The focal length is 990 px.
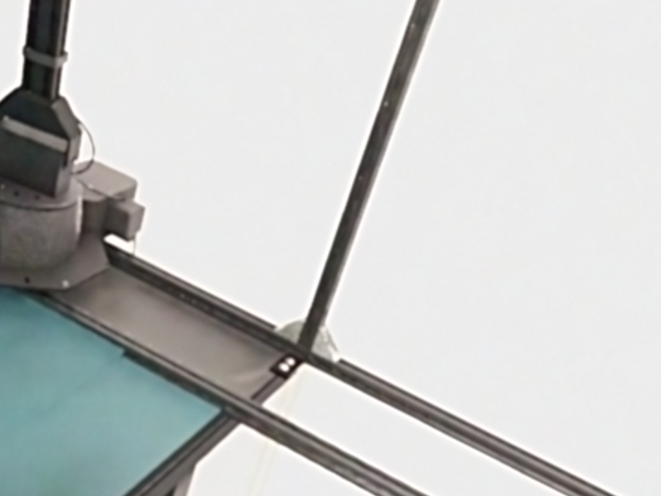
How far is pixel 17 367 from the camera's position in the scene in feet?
3.097

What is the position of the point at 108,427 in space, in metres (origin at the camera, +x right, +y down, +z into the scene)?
(-0.208, 0.170, 0.908)

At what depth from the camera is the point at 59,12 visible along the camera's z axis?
0.957 m

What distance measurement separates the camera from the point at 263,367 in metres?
1.097

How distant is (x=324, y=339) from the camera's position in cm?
111.2

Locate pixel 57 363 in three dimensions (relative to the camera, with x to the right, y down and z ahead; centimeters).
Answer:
(-27.6, 11.7, 97.3)

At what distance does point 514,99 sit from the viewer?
3.852ft

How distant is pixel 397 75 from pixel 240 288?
477 mm

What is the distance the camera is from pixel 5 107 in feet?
3.333

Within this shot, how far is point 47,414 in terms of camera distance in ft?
2.939

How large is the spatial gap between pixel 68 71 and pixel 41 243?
1.437 feet

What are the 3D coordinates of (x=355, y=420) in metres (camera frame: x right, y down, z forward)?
(0.032, 0.236, 1.369)

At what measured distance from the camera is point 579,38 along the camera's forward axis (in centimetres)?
113.2

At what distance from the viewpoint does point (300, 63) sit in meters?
1.256
